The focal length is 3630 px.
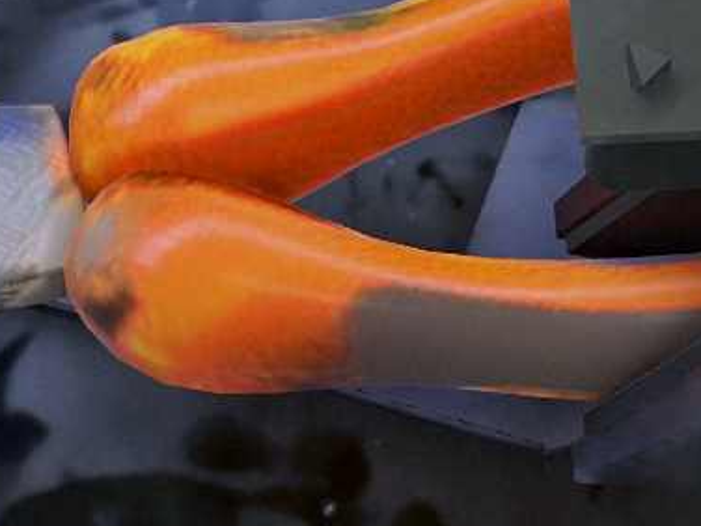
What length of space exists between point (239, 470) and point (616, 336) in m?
0.069

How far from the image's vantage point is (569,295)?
14.90 inches

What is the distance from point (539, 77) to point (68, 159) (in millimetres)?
53

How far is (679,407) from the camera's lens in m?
0.363

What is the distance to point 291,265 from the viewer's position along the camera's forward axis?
383 mm

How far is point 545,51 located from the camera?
0.395m

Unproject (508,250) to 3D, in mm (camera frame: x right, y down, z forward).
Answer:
(19, -1, 431)

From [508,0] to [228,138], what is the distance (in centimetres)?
3.4

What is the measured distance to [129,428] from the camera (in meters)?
0.432

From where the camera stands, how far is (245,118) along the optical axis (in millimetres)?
393

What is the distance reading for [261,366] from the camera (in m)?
0.385

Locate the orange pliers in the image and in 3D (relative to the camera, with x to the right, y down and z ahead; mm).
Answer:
(237, 155), at (-12, -12, 394)

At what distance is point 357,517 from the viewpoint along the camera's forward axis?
42.6 cm

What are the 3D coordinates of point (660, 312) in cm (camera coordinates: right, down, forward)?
(3.2, 0.5, 37.6)
